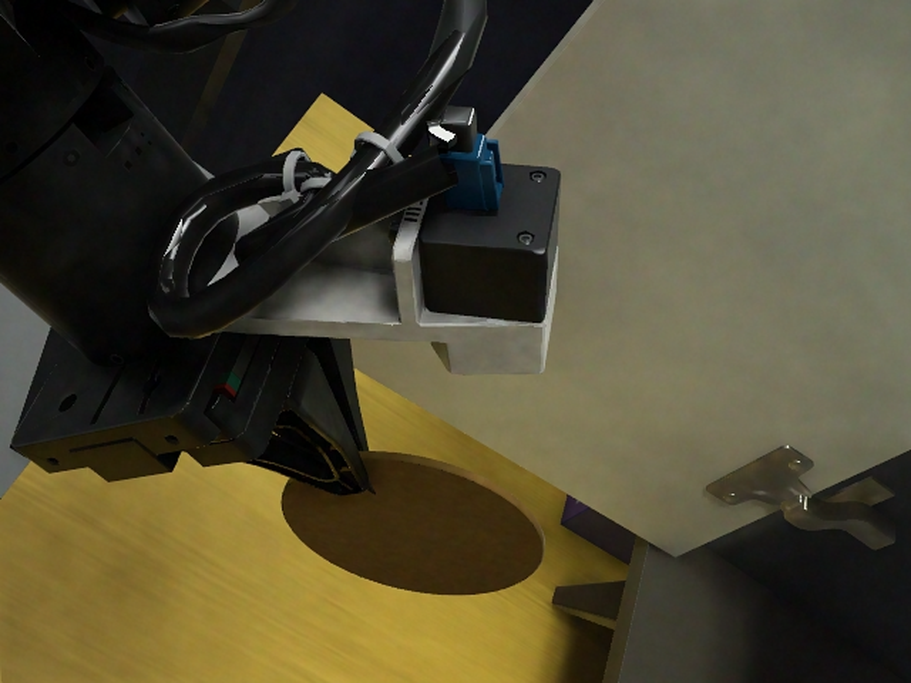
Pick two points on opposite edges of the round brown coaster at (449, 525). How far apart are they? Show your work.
Real span: about 9.7 cm
Opposite edges: (281, 494), (543, 552)
Span in the image = sqrt((543 - 281)^2 + (552 - 494)^2) = 268 px
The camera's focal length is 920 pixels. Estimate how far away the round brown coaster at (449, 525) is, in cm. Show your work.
Distance from the camera = focal length * real span / span in the image = 920 * 9.7 / 268 = 33.3 cm
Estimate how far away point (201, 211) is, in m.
0.219
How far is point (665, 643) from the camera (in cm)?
54.2
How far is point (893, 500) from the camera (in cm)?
51.2
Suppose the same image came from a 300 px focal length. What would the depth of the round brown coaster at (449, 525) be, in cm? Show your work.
Distance from the camera = focal length * real span / span in the image = 300 * 9.7 / 268 = 10.9 cm
